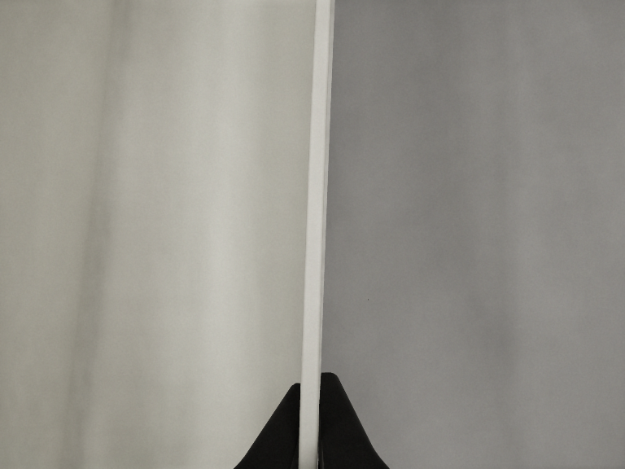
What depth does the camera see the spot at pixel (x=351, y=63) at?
22.3 cm
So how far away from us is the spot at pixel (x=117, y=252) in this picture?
18.2 cm
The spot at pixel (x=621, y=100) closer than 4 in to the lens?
no
